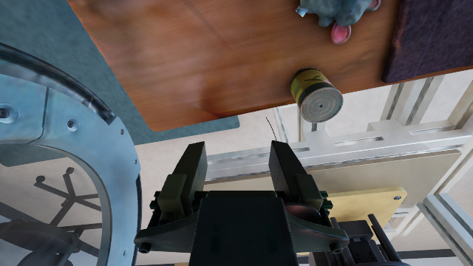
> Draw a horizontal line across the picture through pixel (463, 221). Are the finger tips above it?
Yes
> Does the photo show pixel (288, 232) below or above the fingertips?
Below
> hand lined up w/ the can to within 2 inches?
No
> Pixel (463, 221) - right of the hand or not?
Yes
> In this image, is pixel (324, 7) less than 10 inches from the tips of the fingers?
Yes
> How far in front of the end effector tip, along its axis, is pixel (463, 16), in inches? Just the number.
4.0
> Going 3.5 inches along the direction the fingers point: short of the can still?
No
